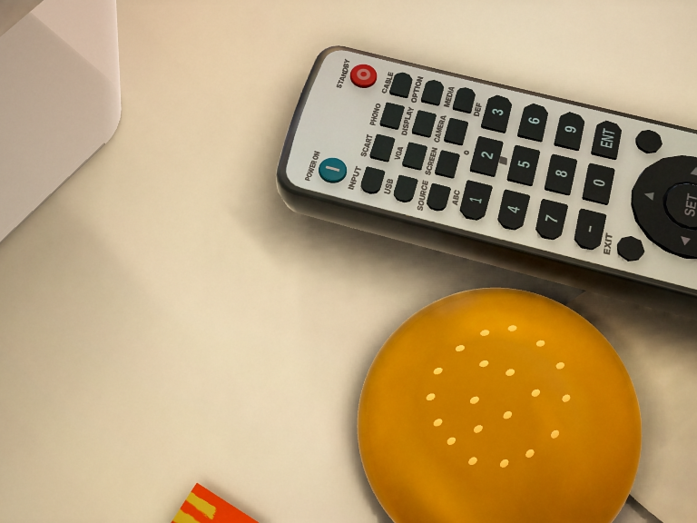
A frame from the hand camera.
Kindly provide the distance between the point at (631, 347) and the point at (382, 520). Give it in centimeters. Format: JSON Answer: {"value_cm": 8.1}
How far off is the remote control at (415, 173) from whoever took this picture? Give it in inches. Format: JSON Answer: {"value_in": 10.5}
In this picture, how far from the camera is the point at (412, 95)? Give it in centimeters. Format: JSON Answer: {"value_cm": 27.7}
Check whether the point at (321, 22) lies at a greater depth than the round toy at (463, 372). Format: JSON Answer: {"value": true}
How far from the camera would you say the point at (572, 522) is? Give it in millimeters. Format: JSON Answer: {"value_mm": 247}
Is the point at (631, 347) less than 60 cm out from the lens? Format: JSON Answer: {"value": true}
